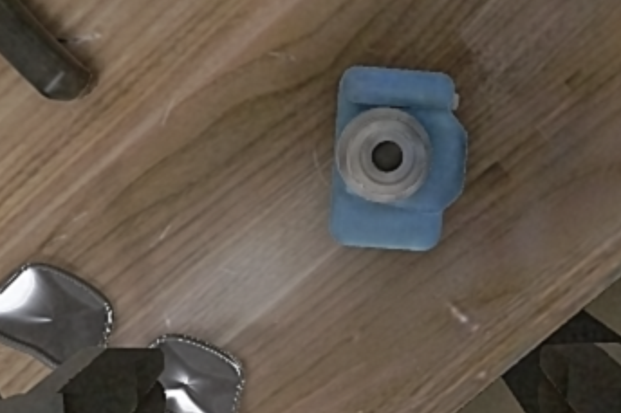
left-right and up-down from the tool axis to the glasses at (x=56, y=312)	left: 14.6 cm, down: 3.8 cm
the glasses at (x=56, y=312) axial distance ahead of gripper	11.5 cm
